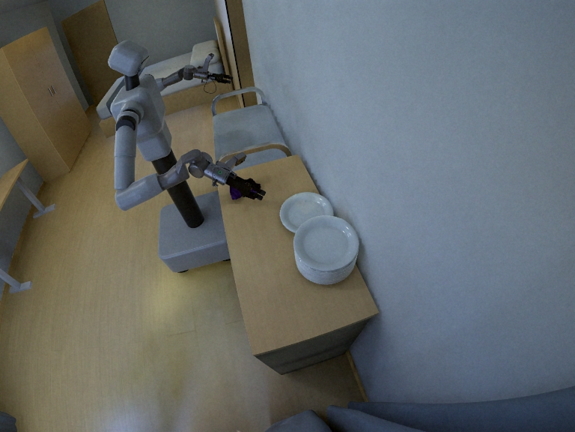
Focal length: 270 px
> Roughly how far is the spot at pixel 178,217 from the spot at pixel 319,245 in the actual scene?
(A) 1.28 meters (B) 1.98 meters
A
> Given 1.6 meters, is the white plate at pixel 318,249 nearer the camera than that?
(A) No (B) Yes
B
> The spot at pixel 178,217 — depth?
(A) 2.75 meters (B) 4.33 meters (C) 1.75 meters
C
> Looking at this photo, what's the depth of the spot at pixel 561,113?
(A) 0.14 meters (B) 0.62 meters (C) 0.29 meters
A
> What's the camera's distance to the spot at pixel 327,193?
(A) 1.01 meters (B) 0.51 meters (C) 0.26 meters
A
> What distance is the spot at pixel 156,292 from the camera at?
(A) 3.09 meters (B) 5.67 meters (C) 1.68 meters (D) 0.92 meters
C
